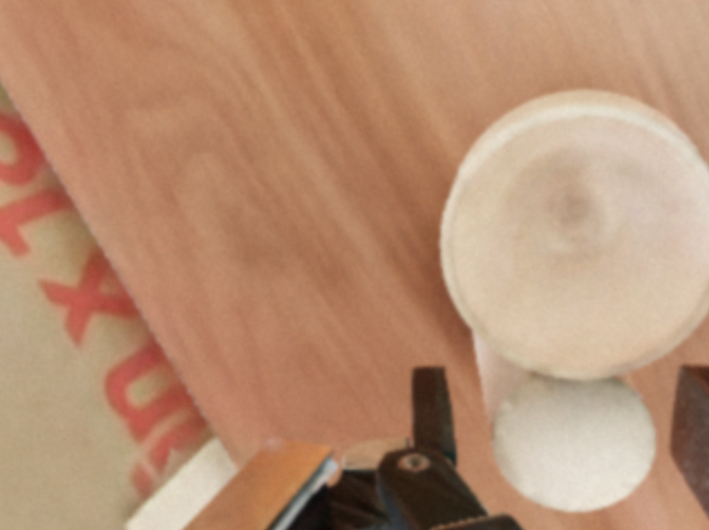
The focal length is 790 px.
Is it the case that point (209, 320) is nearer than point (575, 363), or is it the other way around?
point (575, 363)

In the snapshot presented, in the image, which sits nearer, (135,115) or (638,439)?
(638,439)

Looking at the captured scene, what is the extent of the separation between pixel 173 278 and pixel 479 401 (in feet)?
0.304

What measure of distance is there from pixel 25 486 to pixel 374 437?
0.299 ft

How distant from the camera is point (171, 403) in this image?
0.252 m

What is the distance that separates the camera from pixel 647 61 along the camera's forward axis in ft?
0.602

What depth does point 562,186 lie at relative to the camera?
0.499 feet

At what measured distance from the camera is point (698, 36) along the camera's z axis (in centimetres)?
17.9

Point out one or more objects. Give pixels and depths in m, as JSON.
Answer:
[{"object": "wooden goblet", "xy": [549, 209], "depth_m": 0.154}]

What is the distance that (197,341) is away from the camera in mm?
233

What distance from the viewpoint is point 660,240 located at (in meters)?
0.140

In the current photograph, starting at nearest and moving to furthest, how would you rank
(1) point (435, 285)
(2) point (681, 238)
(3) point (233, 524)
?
(3) point (233, 524)
(2) point (681, 238)
(1) point (435, 285)

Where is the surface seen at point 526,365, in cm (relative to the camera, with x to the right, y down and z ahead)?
(3.0, 1.7, 13.4)

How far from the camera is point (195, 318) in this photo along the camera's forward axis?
231 millimetres

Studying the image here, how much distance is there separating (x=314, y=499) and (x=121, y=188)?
0.456ft

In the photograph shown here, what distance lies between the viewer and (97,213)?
0.229m

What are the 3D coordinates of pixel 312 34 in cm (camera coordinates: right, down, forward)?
(-1.0, -5.7, 20.1)
